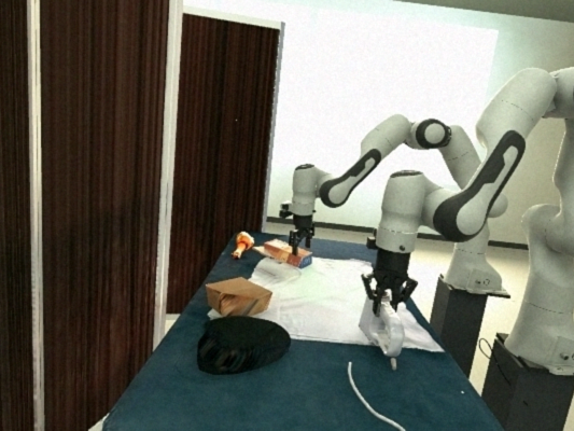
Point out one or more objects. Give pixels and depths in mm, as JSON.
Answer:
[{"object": "black cap", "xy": [243, 347], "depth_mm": 799}, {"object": "white handheld appliance", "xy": [391, 332], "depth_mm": 827}, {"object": "brown box", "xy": [253, 299], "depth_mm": 1027}, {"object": "rubber chicken", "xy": [245, 240], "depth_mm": 1592}]

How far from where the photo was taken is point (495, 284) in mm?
1431

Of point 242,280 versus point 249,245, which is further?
point 249,245

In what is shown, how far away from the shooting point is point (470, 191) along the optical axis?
2.512ft

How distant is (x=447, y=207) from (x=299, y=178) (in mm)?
659

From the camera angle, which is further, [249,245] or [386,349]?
[249,245]

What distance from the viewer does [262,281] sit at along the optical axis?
4.234 feet

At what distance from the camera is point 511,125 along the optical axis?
79.5 cm

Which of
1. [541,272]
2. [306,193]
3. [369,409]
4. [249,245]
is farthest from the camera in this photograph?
[249,245]

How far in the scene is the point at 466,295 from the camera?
4.691ft

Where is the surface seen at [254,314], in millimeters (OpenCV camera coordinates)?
(-88, 269, 1048)

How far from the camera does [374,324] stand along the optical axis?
3.092 feet

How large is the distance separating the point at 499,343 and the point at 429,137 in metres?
0.663

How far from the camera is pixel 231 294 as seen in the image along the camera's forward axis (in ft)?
3.383

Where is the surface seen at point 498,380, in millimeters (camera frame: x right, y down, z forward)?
(570, 446, 1034)

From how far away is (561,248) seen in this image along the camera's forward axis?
89.6 cm

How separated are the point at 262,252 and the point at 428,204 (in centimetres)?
87.2

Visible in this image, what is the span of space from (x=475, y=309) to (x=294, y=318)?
79.0 cm
